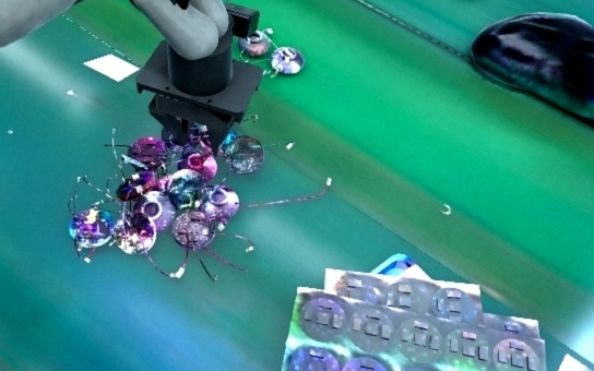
(1) Please determine how far apart the circuit panel at pixel (451, 295) and point (82, 4) are.
[A] 30 cm
[B] 60 cm
Solution: [B] 60 cm
(2) Please determine how far apart point (334, 4) and the black bag at pixel (515, 50) are.
[A] 36 cm
[B] 26 cm
[C] 18 cm
Solution: [B] 26 cm
(3) Please determine how far apart point (379, 355) and point (520, 3) are.
[A] 134 cm
[B] 277 cm
[C] 65 cm
Solution: [C] 65 cm
(4) Please determine how far apart point (186, 50) and point (509, 272) are.
[A] 19 cm
[B] 39 cm
Solution: [B] 39 cm
(5) the depth at point (186, 50)?
[A] 35 cm
[B] 76 cm
[C] 52 cm
Solution: [C] 52 cm
(6) The black bag at pixel (515, 50) — depth?
[A] 82 cm
[B] 166 cm
Solution: [A] 82 cm
(7) Say the depth of the circuit panel at pixel (451, 295).
[A] 58 cm
[B] 90 cm
[C] 139 cm
[D] 37 cm
Solution: [A] 58 cm
(8) the depth at point (509, 272)?
[A] 32 cm
[B] 66 cm
[C] 46 cm
[D] 23 cm
Solution: [B] 66 cm
